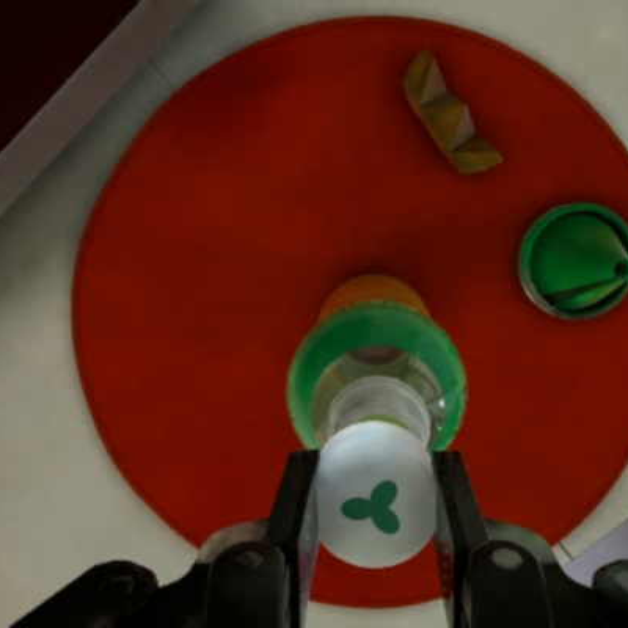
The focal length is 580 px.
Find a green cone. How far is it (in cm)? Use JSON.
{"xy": [567, 269], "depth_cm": 32.1}
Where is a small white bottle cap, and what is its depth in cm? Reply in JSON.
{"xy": [393, 493], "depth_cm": 13.0}
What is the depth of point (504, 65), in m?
0.34
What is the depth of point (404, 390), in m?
0.18
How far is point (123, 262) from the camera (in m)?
0.36
